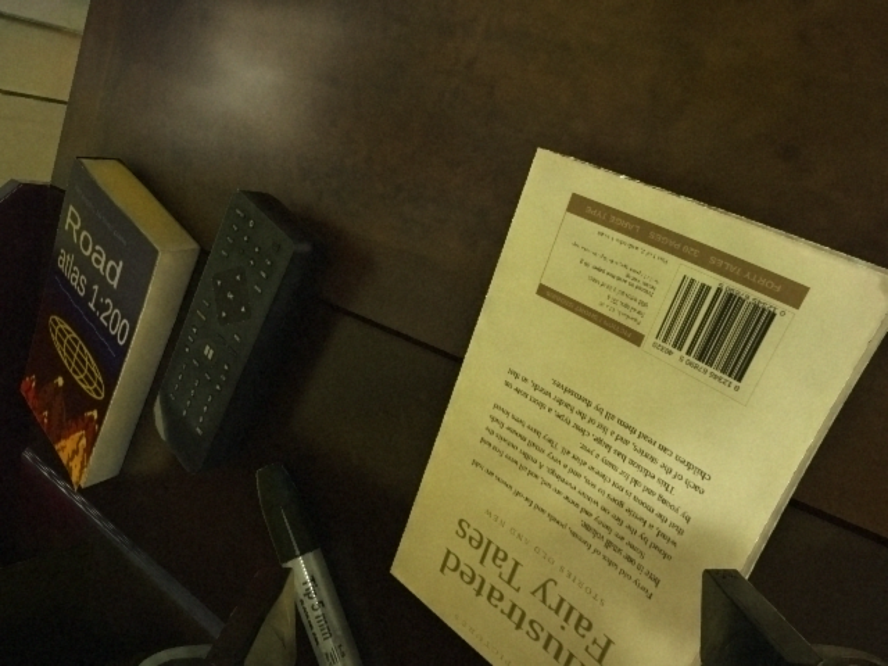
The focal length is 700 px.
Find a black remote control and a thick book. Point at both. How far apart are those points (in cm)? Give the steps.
Black remote control: pixel (242, 311), depth: about 36.0 cm
Thick book: pixel (115, 258), depth: about 42.2 cm
Offset across the image: about 10.0 cm
Depth offset = 42.2 - 36.0 = 6.2 cm
Total distance = sqrt(offset across the image^2 + depth offset^2) = sqrt(10.0^2 + 6.2^2) = 11.8 cm
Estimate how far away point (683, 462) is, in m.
0.230
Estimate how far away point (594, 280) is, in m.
0.248
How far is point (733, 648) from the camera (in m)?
0.129
